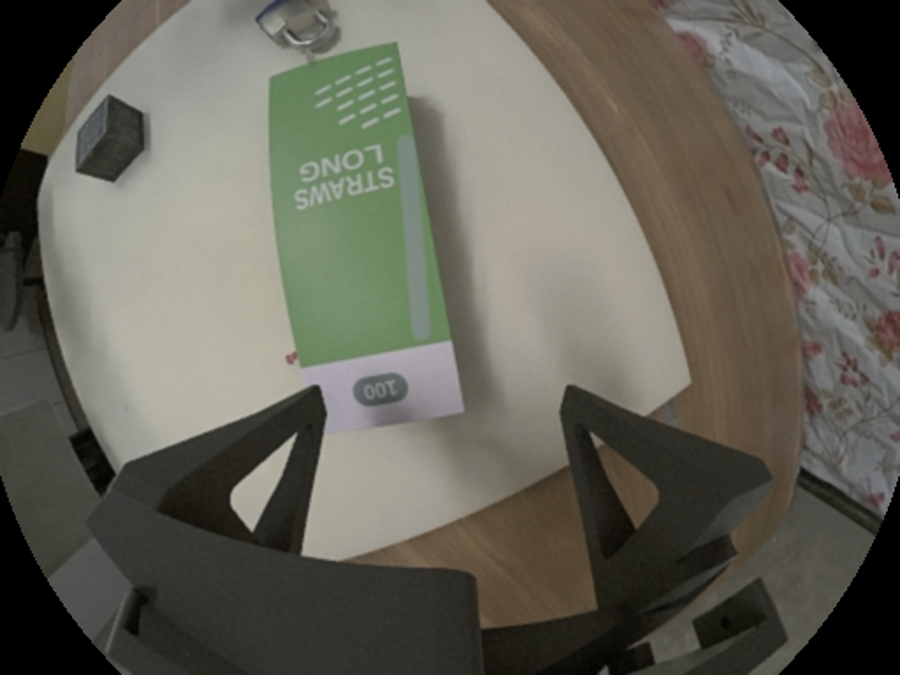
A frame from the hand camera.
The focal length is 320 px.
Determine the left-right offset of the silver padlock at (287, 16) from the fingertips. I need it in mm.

120 mm to the left.

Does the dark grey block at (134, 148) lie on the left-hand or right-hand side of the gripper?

Left.

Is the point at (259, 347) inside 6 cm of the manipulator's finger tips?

No.

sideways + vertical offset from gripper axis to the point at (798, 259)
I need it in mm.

421 mm to the right, then 54 mm up.

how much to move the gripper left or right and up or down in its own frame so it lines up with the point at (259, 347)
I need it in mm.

127 mm to the left, then 25 mm down.

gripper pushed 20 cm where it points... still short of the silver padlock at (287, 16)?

No.

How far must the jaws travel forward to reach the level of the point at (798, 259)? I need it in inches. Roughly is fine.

5 in.

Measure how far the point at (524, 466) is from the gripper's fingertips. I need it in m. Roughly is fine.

0.14 m.

